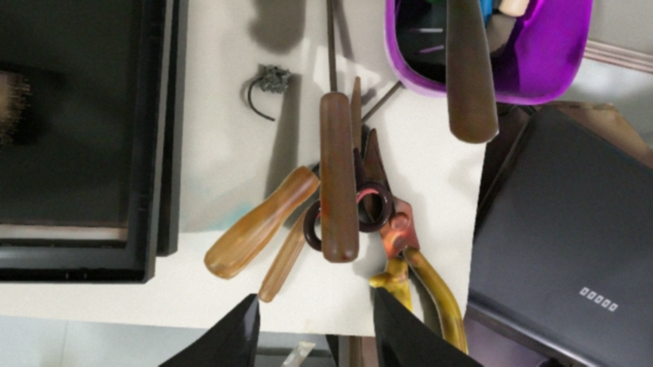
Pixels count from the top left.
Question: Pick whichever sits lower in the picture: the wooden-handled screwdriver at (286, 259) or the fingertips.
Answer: The fingertips are lower in the picture.

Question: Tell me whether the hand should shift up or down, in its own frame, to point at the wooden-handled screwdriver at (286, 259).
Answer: You'd move down.

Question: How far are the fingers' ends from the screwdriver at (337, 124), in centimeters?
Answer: roughly 13.3 cm

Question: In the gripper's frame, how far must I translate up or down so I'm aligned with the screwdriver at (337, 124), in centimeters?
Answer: Go 4.2 cm up.

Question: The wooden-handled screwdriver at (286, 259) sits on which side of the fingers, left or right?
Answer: For the wooden-handled screwdriver at (286, 259), it's left.

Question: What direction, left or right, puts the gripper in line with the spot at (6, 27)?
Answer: For the spot at (6, 27), it's left.

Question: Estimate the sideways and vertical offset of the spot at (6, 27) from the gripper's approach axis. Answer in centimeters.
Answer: Move 16.9 cm left and 10.0 cm up.

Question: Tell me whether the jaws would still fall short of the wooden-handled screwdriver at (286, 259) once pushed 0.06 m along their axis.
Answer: yes

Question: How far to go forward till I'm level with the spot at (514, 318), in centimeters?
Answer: Around 16.3 cm forward.

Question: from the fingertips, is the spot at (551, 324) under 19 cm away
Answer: no

